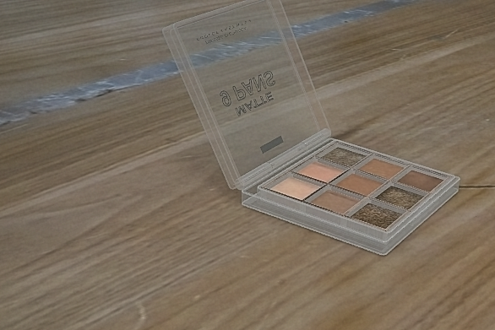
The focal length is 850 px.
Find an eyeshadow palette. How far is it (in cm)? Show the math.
Location: (300, 166)
Edges: (176, 19), (403, 242)
Apparent size = sqrt((403 - 176)**2 + (242 - 19)**2) = 318 px
Real size ~ 12.2 cm
Distance from the camera = focal length * real size / apparent size = 850 * 12.2 / 318 = 32.6 cm
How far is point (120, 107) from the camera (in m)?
0.41
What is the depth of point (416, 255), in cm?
31.7
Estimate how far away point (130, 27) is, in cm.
51.7
